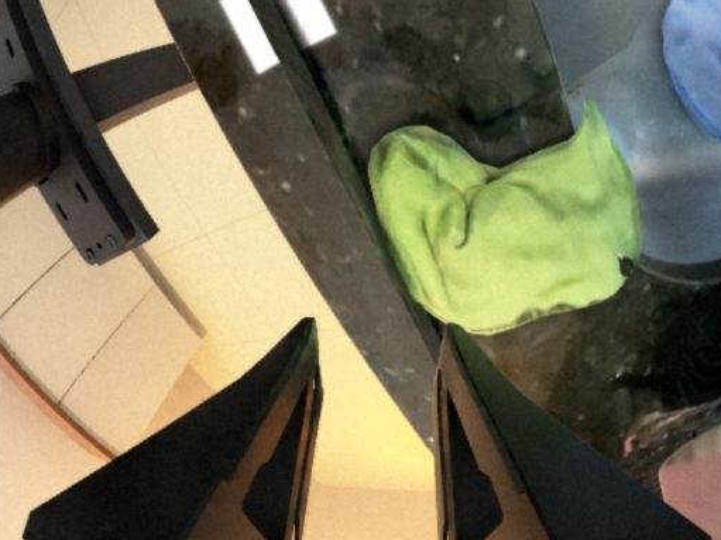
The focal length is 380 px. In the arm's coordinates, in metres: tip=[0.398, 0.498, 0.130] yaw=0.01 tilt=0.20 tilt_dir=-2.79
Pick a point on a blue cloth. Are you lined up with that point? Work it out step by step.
Blue cloth: pixel (704, 30)
Spot straight below the gripper: (420, 188)
Offset right in the picture: about 0.200 m
Offset up in the picture: about 0.114 m
Picture right, in the arm's axes = (cos(yaw), sin(yaw)) = (cos(0.01), sin(0.01)) = (1.000, 0.010)
Picture up, in the arm's axes = (-sin(yaw), cos(yaw)) = (-0.010, 1.000)
Move = offset right * picture right + offset up * picture up = 0.200 * (1.000, 0.010) + 0.114 * (-0.010, 1.000) = (0.199, 0.116) m
Target = tip + move = (0.398, 0.498) + (0.199, 0.116) = (0.597, 0.614) m
Length of the move = sqrt(0.199^2 + 0.116^2) = 0.230 m
Lined up (within 0.02 m)? 0.230 >= 0.02, so no
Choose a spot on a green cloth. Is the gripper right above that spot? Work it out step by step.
Green cloth: pixel (562, 243)
Spot straight below the gripper: (420, 188)
Offset right in the picture: about 0.074 m
Offset up in the picture: about -0.019 m
Picture right, in the arm's axes = (cos(yaw), sin(yaw)) = (cos(0.01), sin(0.01)) = (1.000, 0.010)
Picture up, in the arm's axes = (-sin(yaw), cos(yaw)) = (-0.010, 1.000)
Move = offset right * picture right + offset up * picture up = 0.074 * (1.000, 0.010) + (-0.019) * (-0.010, 1.000) = (0.074, -0.018) m
Target = tip + move = (0.398, 0.498) + (0.074, -0.018) = (0.472, 0.480) m
Length of the move = sqrt(0.074^2 + (-0.018)^2) = 0.076 m
Lined up (within 0.02 m)? 0.076 >= 0.02, so no
